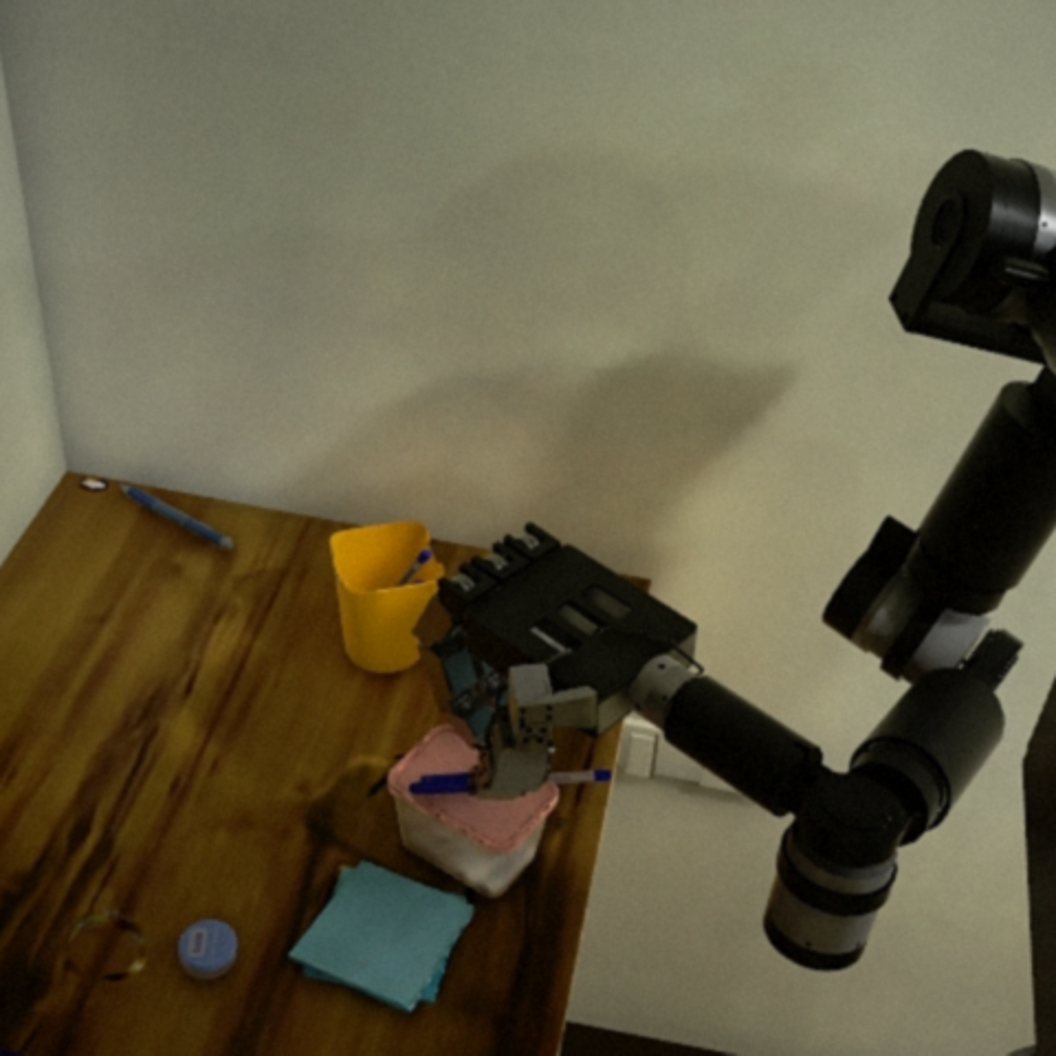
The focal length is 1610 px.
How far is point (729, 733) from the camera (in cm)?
98.2
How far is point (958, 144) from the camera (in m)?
1.14
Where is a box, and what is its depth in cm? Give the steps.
Pixel: (471, 870)
Edge pixels: (402, 840), (532, 860)
Apparent span = √((532 - 402)² + (860 - 840)²) = 132 px
True span ≈ 9.7 cm
Depth = focal length · true span / apparent span = 1610 · 9.7 / 132 = 118.3 cm
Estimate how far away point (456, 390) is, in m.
1.35
